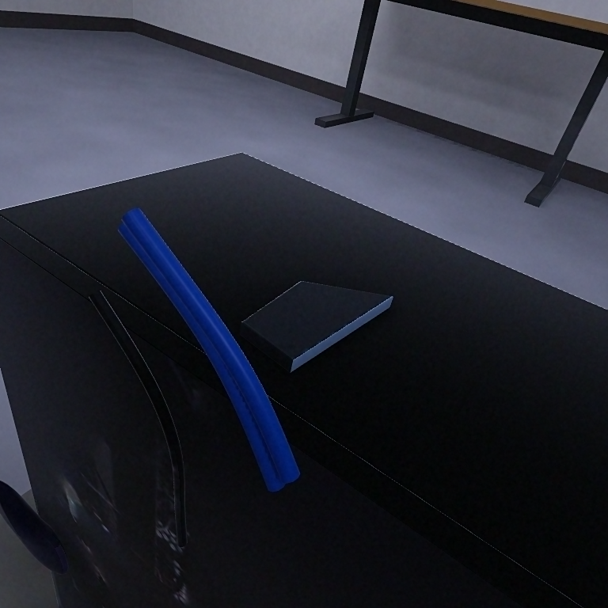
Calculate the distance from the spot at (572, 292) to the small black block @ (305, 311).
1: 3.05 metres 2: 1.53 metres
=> 2
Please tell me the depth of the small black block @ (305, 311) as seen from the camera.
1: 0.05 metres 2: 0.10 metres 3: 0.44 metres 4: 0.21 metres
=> 4
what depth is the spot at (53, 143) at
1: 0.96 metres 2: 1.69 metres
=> 2
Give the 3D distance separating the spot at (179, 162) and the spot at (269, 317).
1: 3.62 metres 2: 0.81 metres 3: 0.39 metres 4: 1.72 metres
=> 4
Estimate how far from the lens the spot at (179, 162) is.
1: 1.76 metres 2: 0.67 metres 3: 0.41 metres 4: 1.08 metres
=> 1
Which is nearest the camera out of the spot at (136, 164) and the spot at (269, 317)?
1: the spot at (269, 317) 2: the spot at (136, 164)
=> 1
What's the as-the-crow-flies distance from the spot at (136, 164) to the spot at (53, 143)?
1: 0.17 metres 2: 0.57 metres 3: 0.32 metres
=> 3
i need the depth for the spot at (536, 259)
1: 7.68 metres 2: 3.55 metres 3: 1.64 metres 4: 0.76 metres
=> 3
